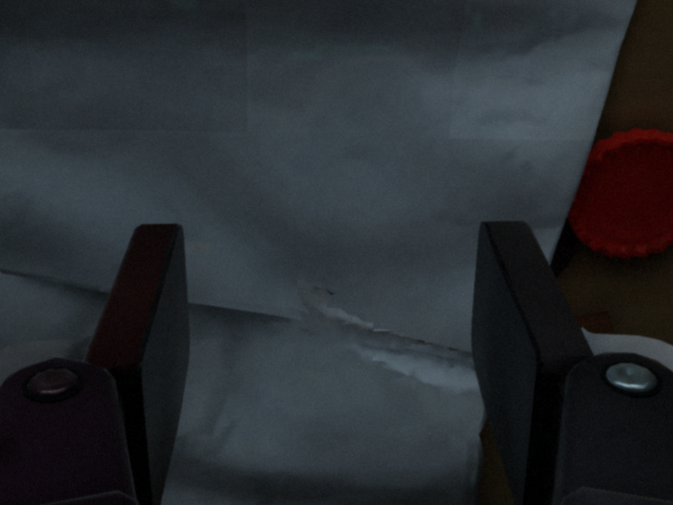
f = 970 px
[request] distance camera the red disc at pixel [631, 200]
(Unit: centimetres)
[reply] Looks like 22.9 cm.
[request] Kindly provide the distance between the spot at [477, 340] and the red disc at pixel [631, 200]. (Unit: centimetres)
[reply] They're about 10.7 cm apart.
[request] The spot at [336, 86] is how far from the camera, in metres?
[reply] Somewhere near 0.207 m.
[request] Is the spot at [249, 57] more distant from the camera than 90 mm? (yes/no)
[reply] yes
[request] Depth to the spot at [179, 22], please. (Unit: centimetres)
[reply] I'd estimate 19.2 cm.
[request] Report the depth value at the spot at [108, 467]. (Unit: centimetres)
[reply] Its depth is about 8.1 cm.
